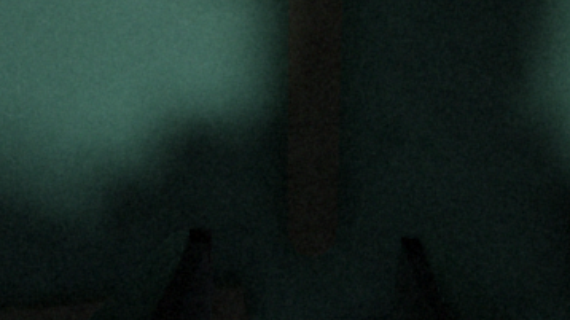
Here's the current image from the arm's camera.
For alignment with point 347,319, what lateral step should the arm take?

10mm to the right

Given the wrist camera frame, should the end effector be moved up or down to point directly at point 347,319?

Down

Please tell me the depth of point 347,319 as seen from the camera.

145mm

